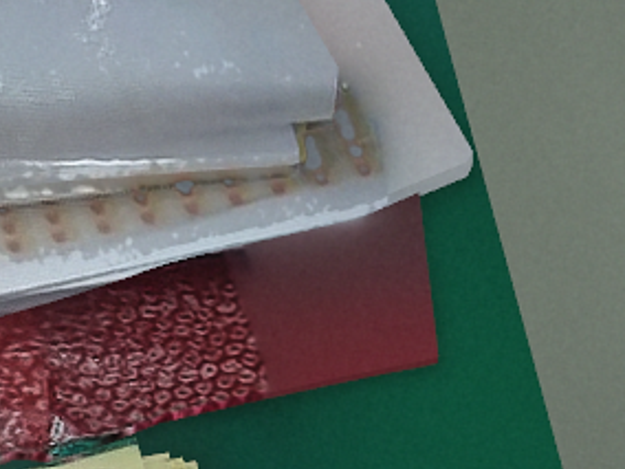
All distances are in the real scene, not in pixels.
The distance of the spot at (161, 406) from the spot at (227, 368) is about 4 cm.
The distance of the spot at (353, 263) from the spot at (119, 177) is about 14 cm.
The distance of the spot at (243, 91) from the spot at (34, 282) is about 16 cm.
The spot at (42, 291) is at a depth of 181 cm.
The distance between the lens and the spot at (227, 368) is 179 cm.
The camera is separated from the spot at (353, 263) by 184 cm.
